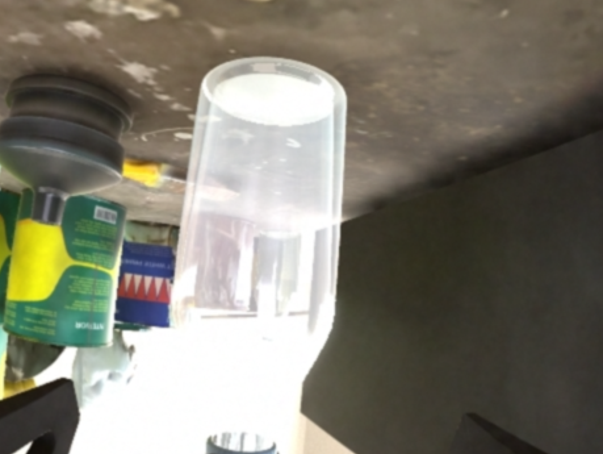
Straight-line distance, the spot at [371, 440] to the closed green yellow can at [53, 266]: 43.6cm.
Measured in 3D, the distance from the spot at [539, 386] to the clear bottle at [254, 240] is 15.1cm.
The range from the camera to the clear bottle at [254, 240] is 15.7cm.
